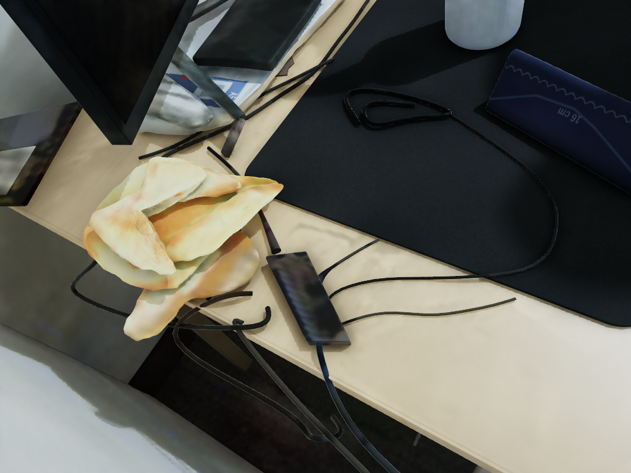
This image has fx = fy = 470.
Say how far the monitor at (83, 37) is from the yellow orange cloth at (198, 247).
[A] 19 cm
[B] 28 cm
[A]

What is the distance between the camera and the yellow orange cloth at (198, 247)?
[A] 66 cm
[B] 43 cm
[B]

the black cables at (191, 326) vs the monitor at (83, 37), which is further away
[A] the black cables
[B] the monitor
[A]

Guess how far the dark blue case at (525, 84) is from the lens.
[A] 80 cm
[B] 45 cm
[B]

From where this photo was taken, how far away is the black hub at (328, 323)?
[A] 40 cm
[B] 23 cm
[A]

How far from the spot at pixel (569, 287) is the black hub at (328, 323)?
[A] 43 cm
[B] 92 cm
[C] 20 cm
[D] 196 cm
[C]

